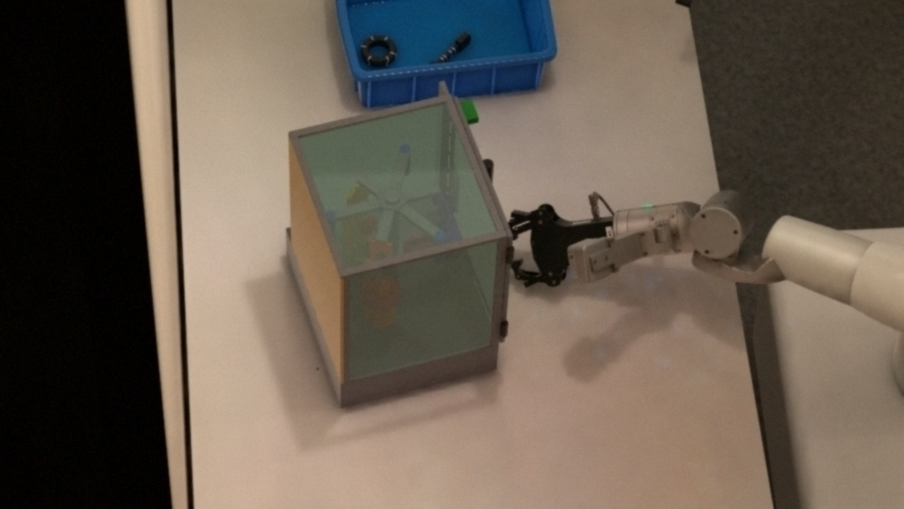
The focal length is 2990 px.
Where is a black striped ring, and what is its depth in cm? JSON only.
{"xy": [380, 41], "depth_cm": 354.3}
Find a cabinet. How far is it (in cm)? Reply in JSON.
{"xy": [408, 238], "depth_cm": 308.8}
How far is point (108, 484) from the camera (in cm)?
405.5
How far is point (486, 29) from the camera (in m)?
3.571
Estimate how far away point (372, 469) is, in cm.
322.3
